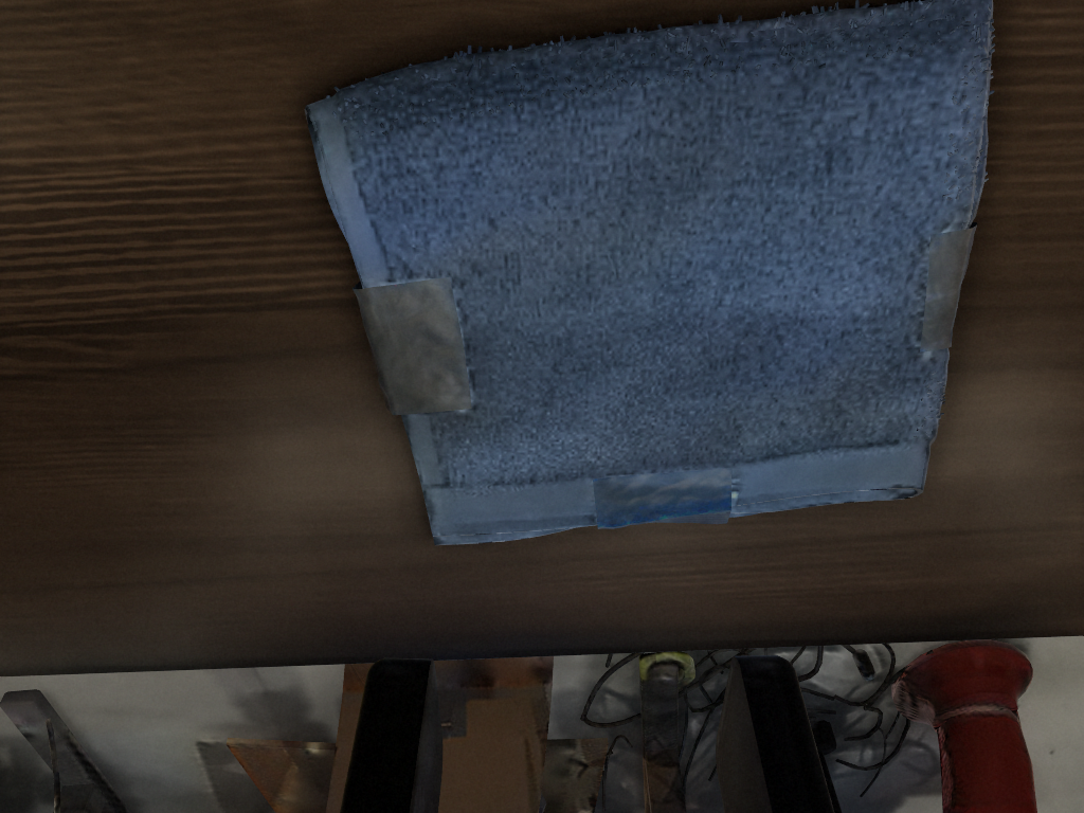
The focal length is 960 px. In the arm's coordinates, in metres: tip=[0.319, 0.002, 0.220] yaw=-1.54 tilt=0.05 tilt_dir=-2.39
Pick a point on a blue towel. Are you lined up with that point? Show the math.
Blue towel: pixel (606, 364)
Spot straight below the gripper: (538, 144)
Offset right in the picture ~ 0.020 m
Offset up in the picture ~ -0.070 m
Picture right, in the arm's axes = (cos(yaw), sin(yaw)) = (cos(-1.54), sin(-1.54)) = (0.031, -1.000)
Picture up, in the arm's axes = (-sin(yaw), cos(yaw)) = (1.000, 0.031)
Move = offset right * picture right + offset up * picture up = 0.020 * (0.031, -1.000) + (-0.070) * (1.000, 0.031) = (-0.069, -0.022) m
Target = tip + move = (0.319, 0.002) + (-0.069, -0.022) = (0.250, -0.020) m
Distance to move = sqrt((-0.069)**2 + (-0.022)**2) = 0.072 m
Lined up (within 0.02 m)? 0.072 >= 0.02, so no
